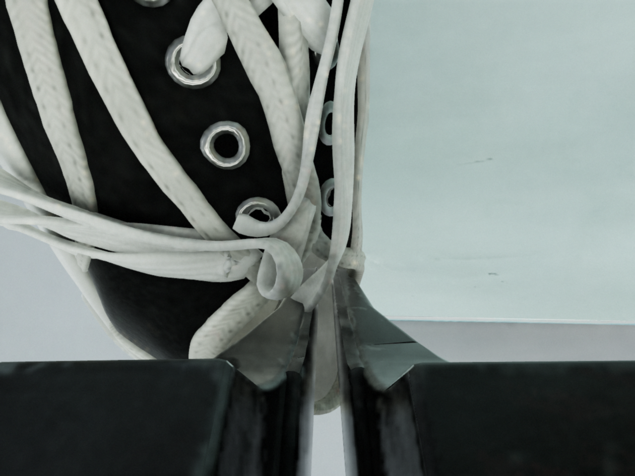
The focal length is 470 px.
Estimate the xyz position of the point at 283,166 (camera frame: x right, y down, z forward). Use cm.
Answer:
(-0.7, -1.4, 9.4)

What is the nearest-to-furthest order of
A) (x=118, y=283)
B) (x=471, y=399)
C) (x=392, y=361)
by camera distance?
(x=471, y=399), (x=392, y=361), (x=118, y=283)

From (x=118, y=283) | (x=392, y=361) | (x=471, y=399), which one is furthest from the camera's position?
(x=118, y=283)

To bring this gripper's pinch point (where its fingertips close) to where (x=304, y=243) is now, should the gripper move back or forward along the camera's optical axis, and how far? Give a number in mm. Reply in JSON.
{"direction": "back", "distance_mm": 43}

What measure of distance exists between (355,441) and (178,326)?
2.25 inches

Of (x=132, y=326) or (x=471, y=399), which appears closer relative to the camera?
(x=471, y=399)

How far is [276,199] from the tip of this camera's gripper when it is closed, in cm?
5.0

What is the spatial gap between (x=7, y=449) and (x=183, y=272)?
6.9 cm

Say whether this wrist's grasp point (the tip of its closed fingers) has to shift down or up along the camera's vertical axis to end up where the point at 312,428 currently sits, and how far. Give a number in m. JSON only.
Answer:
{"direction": "down", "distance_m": 0.041}

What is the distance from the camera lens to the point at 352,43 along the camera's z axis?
86 millimetres

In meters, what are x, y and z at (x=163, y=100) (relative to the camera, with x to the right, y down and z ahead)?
(-0.029, -0.026, 0.088)

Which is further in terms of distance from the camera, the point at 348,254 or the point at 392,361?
the point at 348,254

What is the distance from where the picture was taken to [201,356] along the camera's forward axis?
0.380ft

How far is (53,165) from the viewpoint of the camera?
0.308 feet

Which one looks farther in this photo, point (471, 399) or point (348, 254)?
point (348, 254)

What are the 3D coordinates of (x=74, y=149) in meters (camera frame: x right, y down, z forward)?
(-0.046, -0.017, 0.089)

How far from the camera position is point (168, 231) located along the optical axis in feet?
0.315

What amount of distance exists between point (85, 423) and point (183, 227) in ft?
0.218

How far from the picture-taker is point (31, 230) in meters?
0.108

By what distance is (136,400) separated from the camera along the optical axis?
0.034 metres

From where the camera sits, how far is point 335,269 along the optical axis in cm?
10.0

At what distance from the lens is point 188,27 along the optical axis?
83 mm

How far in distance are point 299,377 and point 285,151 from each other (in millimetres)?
44

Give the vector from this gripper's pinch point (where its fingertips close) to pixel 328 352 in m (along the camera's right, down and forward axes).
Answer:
(0.002, 0.034, 0.028)

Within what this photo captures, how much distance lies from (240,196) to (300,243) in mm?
16

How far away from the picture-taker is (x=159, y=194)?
3.72 inches
